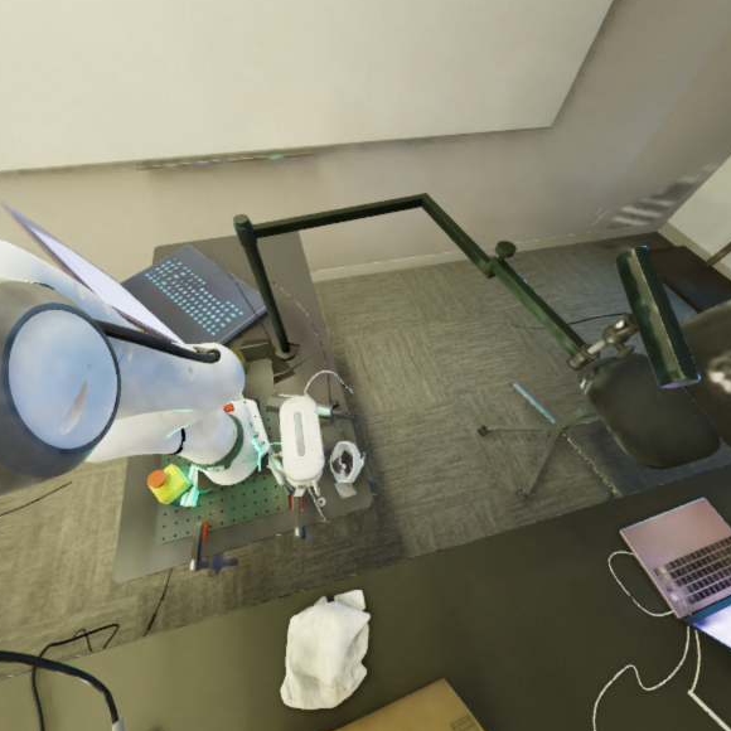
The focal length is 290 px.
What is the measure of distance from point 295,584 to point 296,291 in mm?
1323

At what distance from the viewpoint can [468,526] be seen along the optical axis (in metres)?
1.50

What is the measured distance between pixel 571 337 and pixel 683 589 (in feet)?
2.95

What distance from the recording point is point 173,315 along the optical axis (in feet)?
3.15

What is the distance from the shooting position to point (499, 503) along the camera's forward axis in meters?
1.57

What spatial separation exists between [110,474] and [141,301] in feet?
3.79

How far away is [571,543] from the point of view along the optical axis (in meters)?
0.85

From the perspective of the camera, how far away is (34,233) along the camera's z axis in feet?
2.35

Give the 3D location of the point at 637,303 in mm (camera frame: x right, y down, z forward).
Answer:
(328, -74, 371)

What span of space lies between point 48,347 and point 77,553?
1.96 metres

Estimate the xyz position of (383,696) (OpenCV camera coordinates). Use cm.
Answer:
(3.9, 76.3, 64.6)

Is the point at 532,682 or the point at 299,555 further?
the point at 299,555

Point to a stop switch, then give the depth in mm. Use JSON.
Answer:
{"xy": [170, 489], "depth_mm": 624}

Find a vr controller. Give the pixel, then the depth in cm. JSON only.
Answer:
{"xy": [342, 465], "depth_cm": 66.8}

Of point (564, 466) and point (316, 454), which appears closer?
point (316, 454)

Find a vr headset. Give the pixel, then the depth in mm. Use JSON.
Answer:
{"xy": [306, 459], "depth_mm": 555}

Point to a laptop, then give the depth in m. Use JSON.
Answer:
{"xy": [700, 565], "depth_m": 0.830}

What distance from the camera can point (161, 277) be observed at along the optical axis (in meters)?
1.05

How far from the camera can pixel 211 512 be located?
670 millimetres

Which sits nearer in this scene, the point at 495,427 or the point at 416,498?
the point at 416,498

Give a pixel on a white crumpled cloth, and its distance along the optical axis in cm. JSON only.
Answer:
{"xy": [315, 684], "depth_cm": 63.9}

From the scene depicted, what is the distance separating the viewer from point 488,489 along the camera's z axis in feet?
5.28
